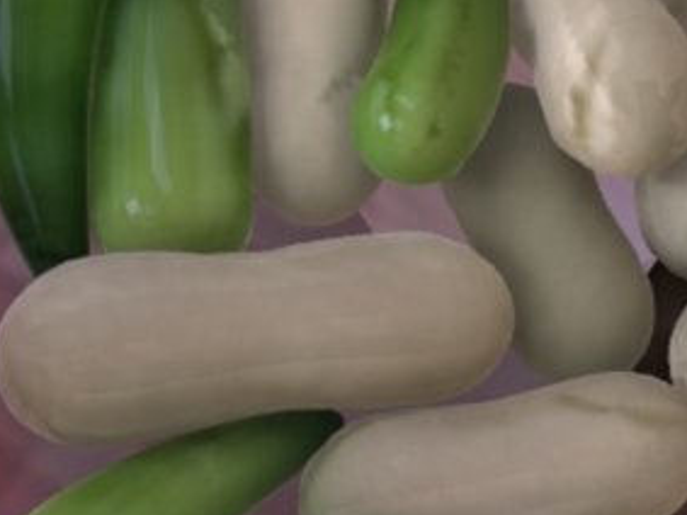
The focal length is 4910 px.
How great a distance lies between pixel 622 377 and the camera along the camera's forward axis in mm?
431

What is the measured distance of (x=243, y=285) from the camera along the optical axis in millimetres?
423

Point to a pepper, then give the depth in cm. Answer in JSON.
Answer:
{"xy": [35, 115], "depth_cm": 42.9}

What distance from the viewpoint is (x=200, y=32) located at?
43.4 cm

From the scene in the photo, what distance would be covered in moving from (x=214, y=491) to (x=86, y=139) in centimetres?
3.4

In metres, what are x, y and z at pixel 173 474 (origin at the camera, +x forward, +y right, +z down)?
(0.420, -0.015, 0.019)

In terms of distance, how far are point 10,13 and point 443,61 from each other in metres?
0.038

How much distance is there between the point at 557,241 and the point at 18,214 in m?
0.048

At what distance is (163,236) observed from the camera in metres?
0.428

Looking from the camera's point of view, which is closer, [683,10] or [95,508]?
[95,508]

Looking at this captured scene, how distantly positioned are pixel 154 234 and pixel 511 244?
33 millimetres

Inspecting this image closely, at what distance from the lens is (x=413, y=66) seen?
1.412 ft

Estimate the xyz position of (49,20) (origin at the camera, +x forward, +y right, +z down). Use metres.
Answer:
(0.429, -0.026, -0.021)

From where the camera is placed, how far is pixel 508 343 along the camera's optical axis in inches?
17.07

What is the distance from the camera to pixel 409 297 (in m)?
0.426

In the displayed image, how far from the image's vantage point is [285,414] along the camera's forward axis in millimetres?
431
